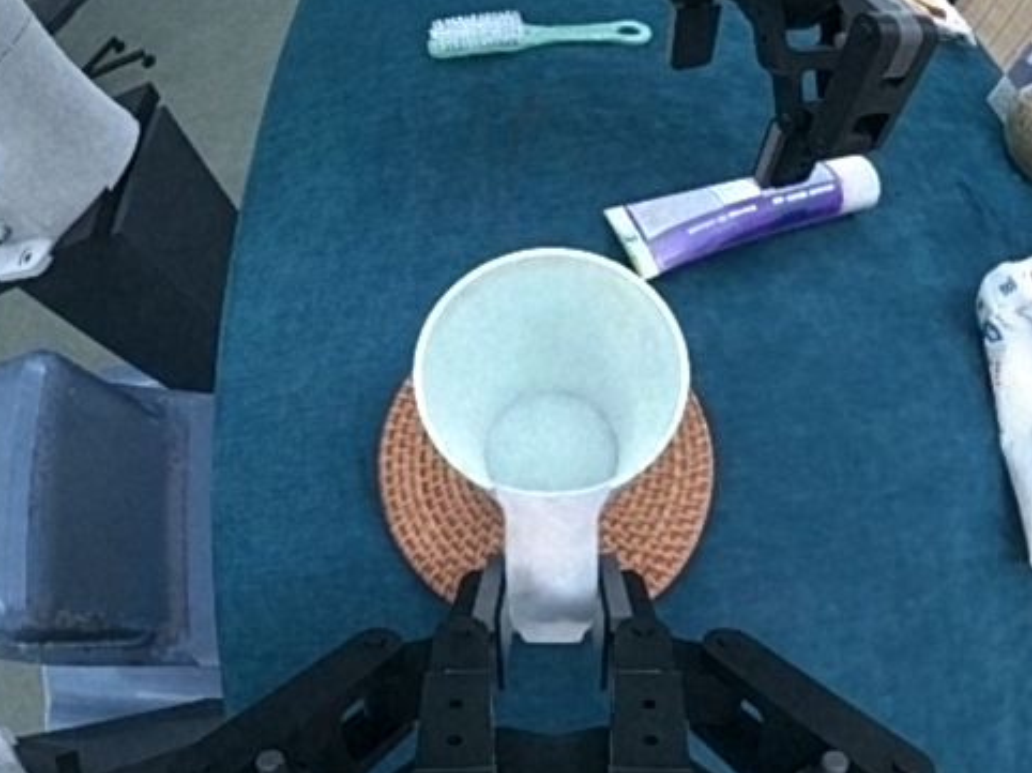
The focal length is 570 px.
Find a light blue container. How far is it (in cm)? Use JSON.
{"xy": [562, 407], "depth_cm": 26.2}
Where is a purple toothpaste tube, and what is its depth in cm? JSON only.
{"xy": [696, 228], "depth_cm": 27.7}
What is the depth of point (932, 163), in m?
0.325
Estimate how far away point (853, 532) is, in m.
0.259
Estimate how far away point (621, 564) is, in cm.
24.8
